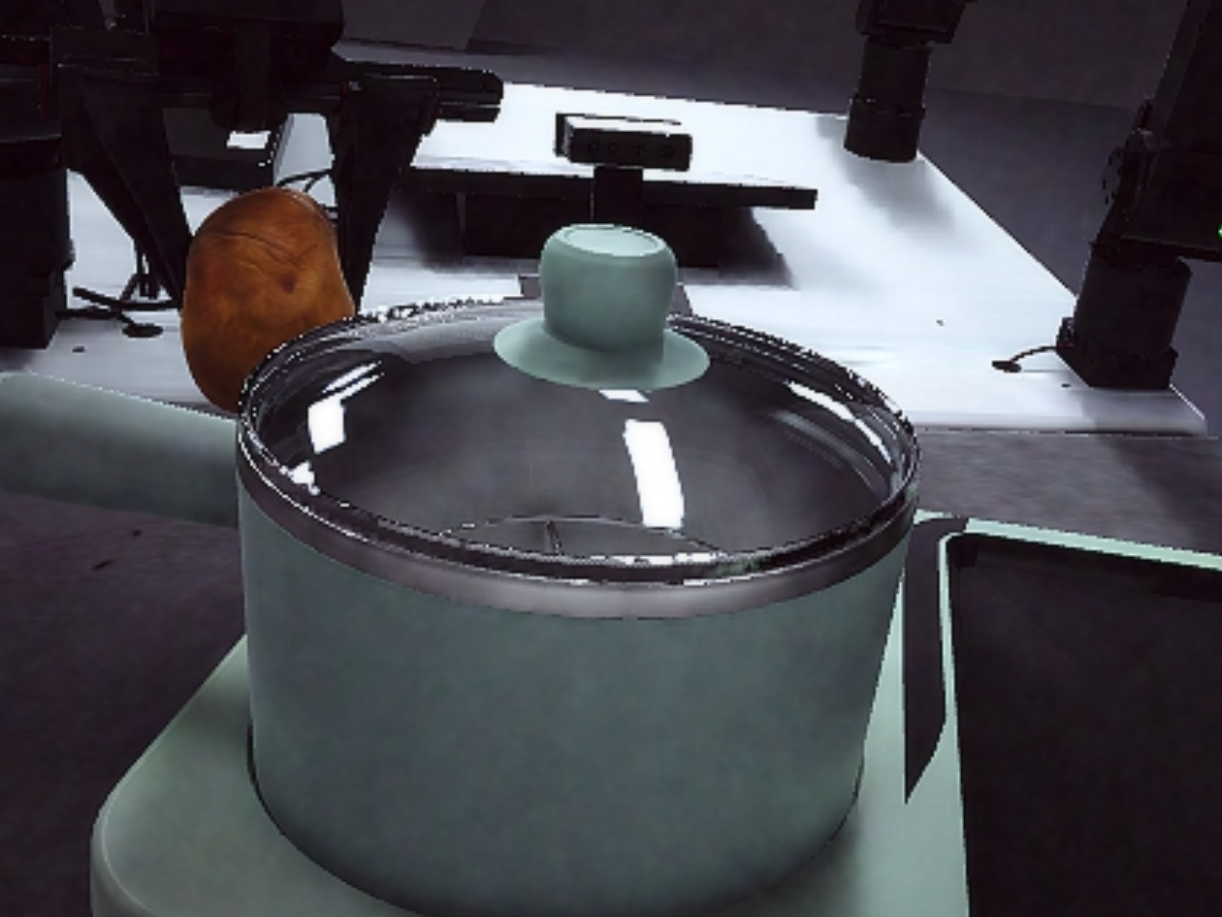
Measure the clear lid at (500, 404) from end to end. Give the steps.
Physical span ≈ 15.4 cm
Edges: (238, 404), (893, 404)
Span in the image = 893 − 238 = 655 px
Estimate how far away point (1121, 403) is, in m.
0.818
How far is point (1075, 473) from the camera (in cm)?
72.4
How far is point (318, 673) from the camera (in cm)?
28.6
